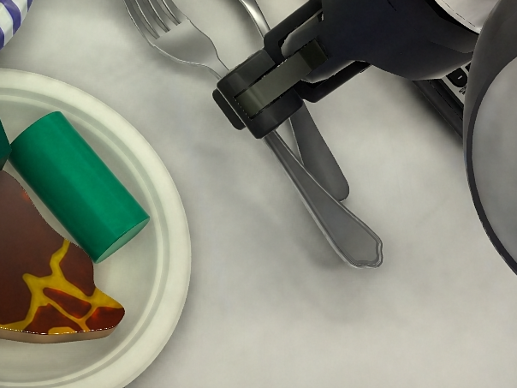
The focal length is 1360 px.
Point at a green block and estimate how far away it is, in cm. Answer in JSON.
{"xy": [83, 214], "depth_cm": 55.9}
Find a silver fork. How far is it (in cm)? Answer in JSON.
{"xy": [172, 43], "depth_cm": 61.8}
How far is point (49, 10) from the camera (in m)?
0.62
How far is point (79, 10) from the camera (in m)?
0.63
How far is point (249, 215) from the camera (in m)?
0.62
